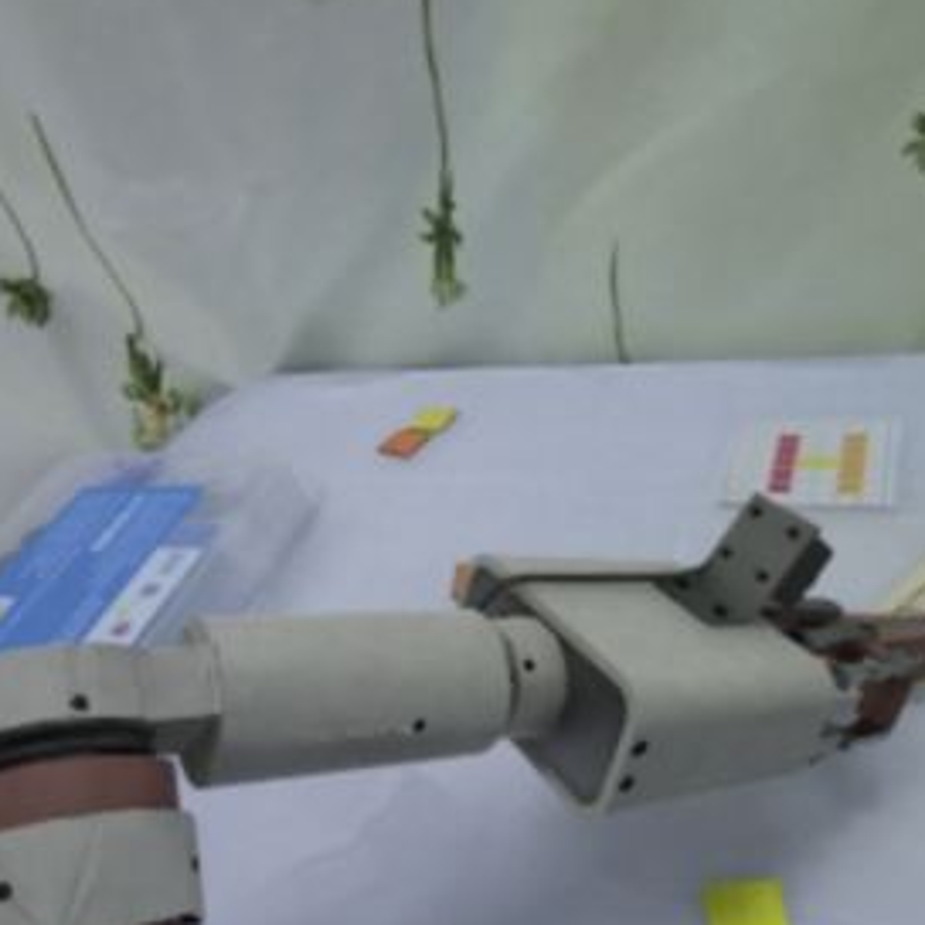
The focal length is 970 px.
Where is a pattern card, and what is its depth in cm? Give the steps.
Pixel: (821, 474)
Edge pixels: (732, 464), (896, 464)
Apparent span = 896 - 732 = 164 px
True span ~ 8.2 cm
Distance = focal length * true span / apparent span = 970 * 8.2 / 164 = 48.5 cm
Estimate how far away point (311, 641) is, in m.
0.23
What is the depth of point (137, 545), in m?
0.51
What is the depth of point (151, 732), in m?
0.22
